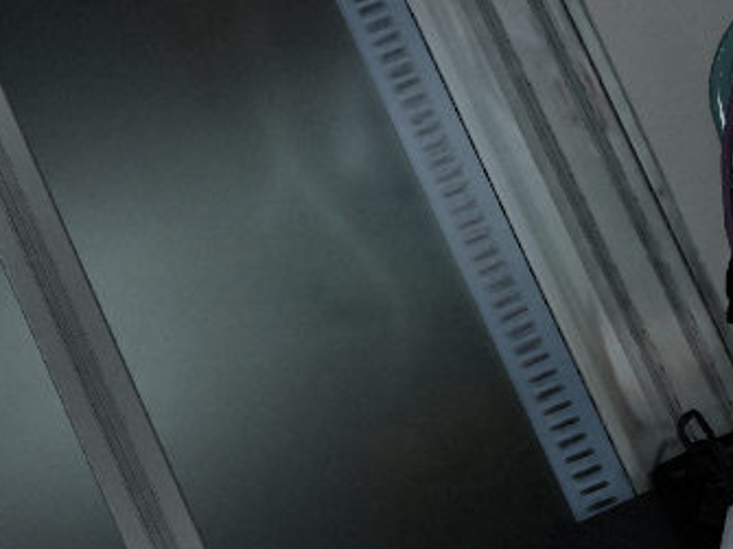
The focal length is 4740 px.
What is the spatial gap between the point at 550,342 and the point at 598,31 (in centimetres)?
20.6

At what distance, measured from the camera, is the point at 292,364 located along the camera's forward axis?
293.7 cm

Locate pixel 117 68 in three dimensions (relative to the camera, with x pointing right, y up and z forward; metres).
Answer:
(-0.157, 0.130, 2.994)

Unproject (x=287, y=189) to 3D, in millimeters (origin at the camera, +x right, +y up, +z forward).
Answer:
(-49, 53, 2967)

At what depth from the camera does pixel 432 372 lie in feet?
9.616

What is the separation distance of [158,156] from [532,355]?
10.57 inches

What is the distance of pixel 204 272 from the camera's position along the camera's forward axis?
295.6 cm

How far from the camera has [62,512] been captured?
2921 millimetres

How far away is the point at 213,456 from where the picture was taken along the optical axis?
292.5 cm

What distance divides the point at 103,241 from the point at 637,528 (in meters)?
0.381

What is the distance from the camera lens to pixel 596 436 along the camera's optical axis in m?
2.915

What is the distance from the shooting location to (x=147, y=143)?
298.0 cm

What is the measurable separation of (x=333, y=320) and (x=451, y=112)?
0.501 ft

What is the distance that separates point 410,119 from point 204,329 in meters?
0.186

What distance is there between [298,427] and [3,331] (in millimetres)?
195

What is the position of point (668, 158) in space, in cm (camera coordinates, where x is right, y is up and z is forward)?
(18.9, 7.3, 296.5)

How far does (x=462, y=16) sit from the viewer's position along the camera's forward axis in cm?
299.0

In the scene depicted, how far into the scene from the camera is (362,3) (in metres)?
2.998
